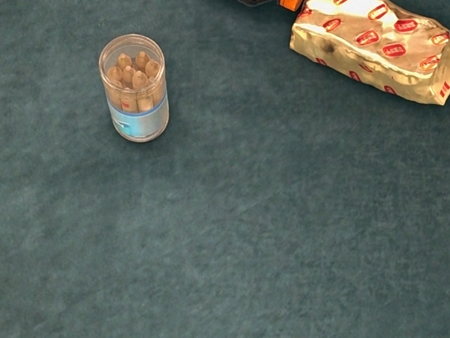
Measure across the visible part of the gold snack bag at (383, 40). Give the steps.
Real size ≈ 8.0 cm
Edges: (365, 83), (398, 6)
Size in pixels = sqrt((398 - 365)^2 + (83 - 6)^2) = 84 px
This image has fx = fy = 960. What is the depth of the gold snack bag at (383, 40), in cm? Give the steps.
Distance = focal length * real size / size in pixels = 960 * 8.0 / 84 = 91.4 cm
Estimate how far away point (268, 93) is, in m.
0.920
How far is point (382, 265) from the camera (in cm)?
86.7
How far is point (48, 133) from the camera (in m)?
0.893
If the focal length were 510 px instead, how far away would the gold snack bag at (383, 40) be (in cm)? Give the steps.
Distance = focal length * real size / size in pixels = 510 * 8.0 / 84 = 48.6 cm
